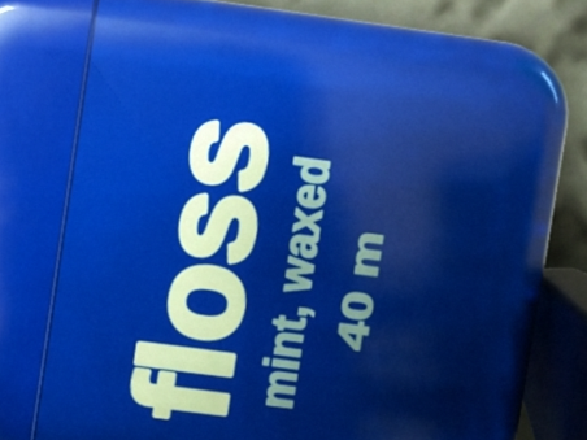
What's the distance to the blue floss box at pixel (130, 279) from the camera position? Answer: 10.2 cm
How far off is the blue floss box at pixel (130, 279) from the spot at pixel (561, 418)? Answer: 3.6 cm
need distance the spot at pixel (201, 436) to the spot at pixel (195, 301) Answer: 1.1 cm
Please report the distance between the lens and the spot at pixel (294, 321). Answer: 10.4 cm
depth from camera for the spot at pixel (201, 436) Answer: 10.4 cm
